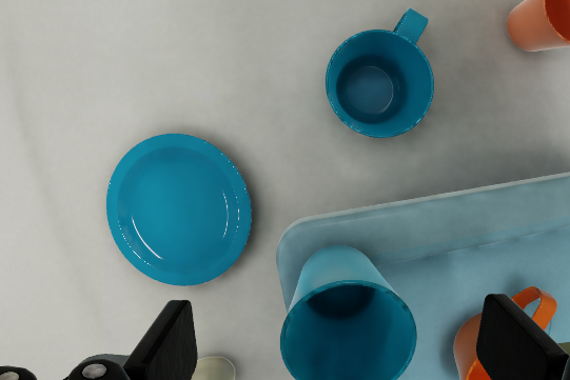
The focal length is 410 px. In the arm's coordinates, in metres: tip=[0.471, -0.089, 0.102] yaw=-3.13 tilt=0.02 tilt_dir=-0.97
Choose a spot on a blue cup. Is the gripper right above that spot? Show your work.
Blue cup: pixel (333, 342)
Going straight down, the gripper lands at: (332, 264)
Gap right in the image ≈ 0.001 m
Gap up in the image ≈ -0.024 m
Image right, in the arm's axes = (cos(yaw), sin(yaw)) = (cos(-3.13), sin(-3.13)) = (-1.000, -0.012)
Image up, in the arm's axes = (-sin(yaw), cos(yaw)) = (0.012, -1.000)
Move = gap right × image right + gap up × image up = 0.001 × (-1.000, -0.012) + (-0.024) × (0.012, -1.000) = (-0.001, 0.024) m
Target = tip + move = (0.471, -0.089) + (-0.001, 0.024) = (0.470, -0.065) m
Length of the move = √((-0.001)² + 0.024²) = 0.024 m
Lined up (within 0.02 m)? 0.024 ≥ 0.02, so no
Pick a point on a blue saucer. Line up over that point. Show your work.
Blue saucer: pixel (162, 206)
Going straight down, the gripper lands at: (332, 264)
Gap right in the image ≈ -0.103 m
Gap up in the image ≈ 0.007 m
Image right, in the arm's axes = (cos(yaw), sin(yaw)) = (cos(-3.13), sin(-3.13)) = (-1.000, -0.012)
Image up, in the arm's axes = (-sin(yaw), cos(yaw)) = (0.012, -1.000)
Move = gap right × image right + gap up × image up = -0.103 × (-1.000, -0.012) + 0.007 × (0.012, -1.000) = (0.103, -0.006) m
Target = tip + move = (0.471, -0.089) + (0.103, -0.006) = (0.574, -0.095) m
Length of the move = √(0.103² + (-0.006)²) = 0.103 m
Lined up before moving (within 0.02 m)? 0.103 ≥ 0.02, so no
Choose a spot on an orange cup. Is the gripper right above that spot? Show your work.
Orange cup: pixel (566, 13)
Going straight down, the gripper lands at: (332, 264)
Gap right in the image ≈ 0.150 m
Gap up in the image ≈ 0.135 m
Image right, in the arm's axes = (cos(yaw), sin(yaw)) = (cos(-3.13), sin(-3.13)) = (-1.000, -0.012)
Image up, in the arm's axes = (-sin(yaw), cos(yaw)) = (0.012, -1.000)
Move = gap right × image right + gap up × image up = 0.150 × (-1.000, -0.012) + 0.135 × (0.012, -1.000) = (-0.148, -0.137) m
Target = tip + move = (0.471, -0.089) + (-0.148, -0.137) = (0.323, -0.226) m
Length of the move = √((-0.148)² + (-0.137)²) = 0.202 m
Lined up (within 0.02 m)? 0.202 ≥ 0.02, so no
